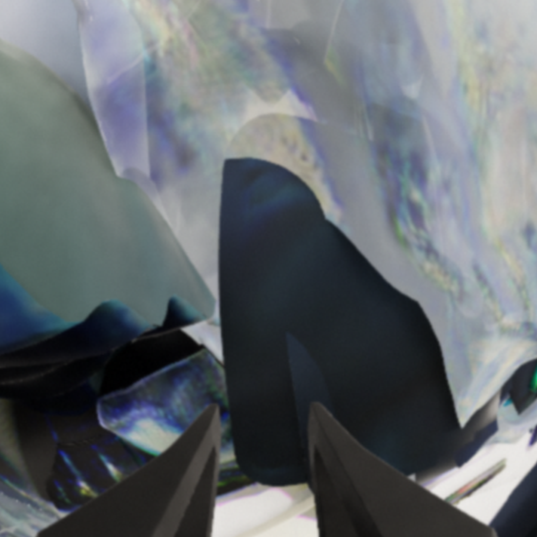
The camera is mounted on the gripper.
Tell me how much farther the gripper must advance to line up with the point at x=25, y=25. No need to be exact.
0.09 m.
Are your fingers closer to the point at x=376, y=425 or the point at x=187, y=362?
The point at x=187, y=362.
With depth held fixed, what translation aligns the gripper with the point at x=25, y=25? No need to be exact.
0.16 m left / 0.20 m up.
